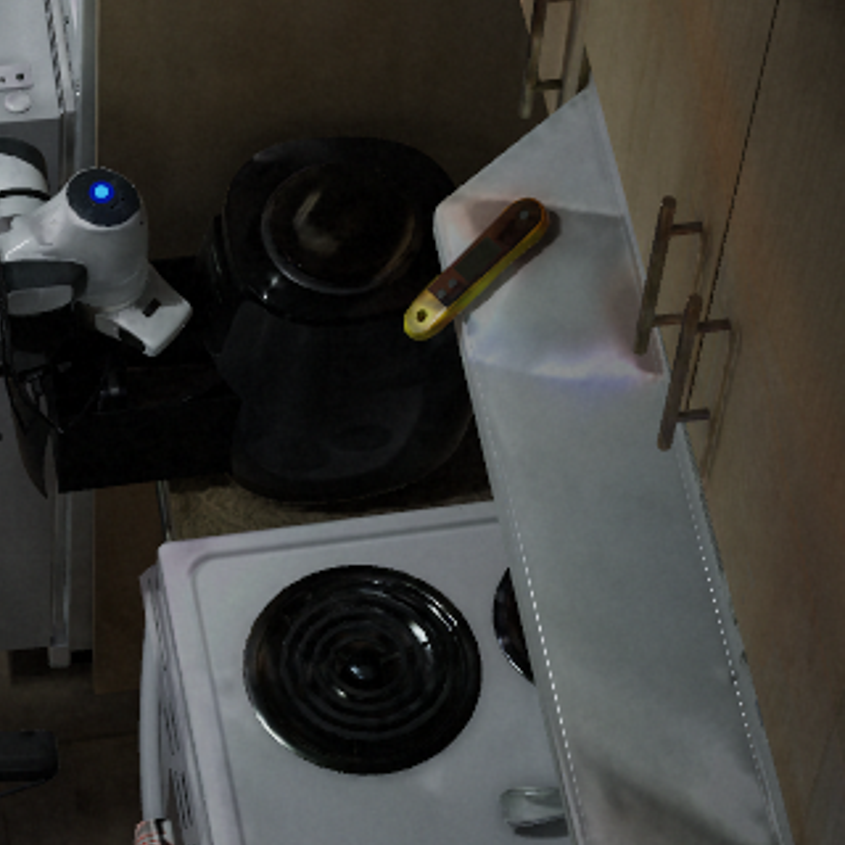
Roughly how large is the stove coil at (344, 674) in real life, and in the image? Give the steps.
Real size ≈ 17.2 cm
Edge pixels: (287, 693), (451, 641)
Size in the image = √((451 − 287)² + (693 − 641)²) = 172 px
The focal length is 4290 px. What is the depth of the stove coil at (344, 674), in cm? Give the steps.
Distance = focal length × real size / size in the image = 4290 × 17.2 / 172 = 429.0 cm
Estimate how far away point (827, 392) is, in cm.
298.7
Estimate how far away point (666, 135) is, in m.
3.39
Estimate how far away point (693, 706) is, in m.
3.41
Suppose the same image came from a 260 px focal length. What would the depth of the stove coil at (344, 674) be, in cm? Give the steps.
Distance = focal length × real size / size in the image = 260 × 17.2 / 172 = 26.0 cm
